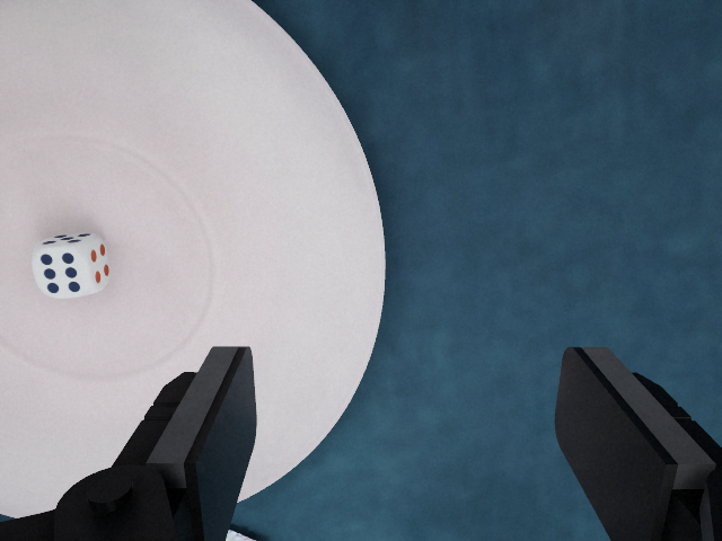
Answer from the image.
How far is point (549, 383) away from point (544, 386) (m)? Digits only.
0.002

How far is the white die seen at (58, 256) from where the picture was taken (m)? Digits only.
0.173

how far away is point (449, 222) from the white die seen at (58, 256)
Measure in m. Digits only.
0.128

